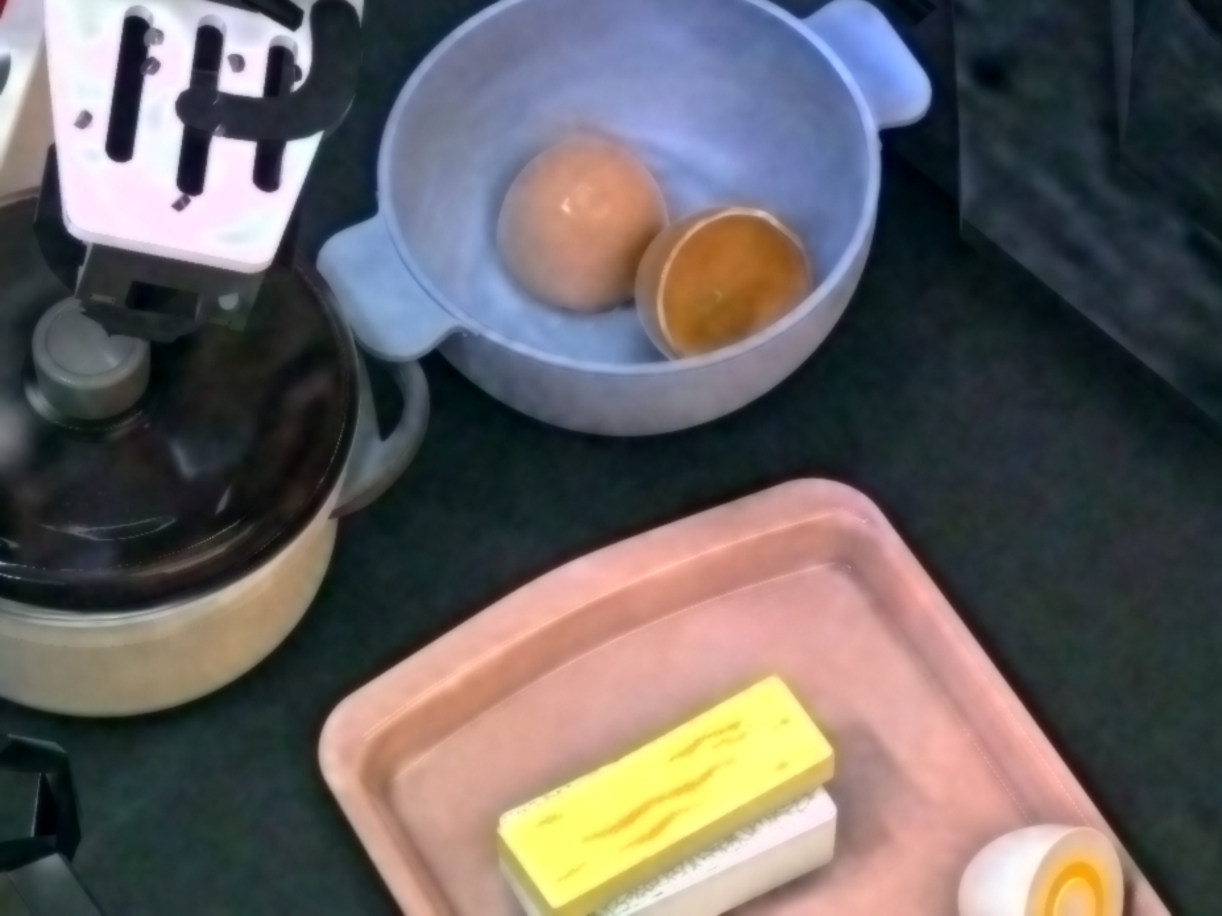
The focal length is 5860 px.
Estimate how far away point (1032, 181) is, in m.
1.423
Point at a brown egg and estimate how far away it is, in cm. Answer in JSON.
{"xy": [603, 233], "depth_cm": 142.1}
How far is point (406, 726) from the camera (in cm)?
135.7
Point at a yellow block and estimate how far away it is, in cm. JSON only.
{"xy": [658, 828], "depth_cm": 131.4}
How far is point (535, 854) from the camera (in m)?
1.309
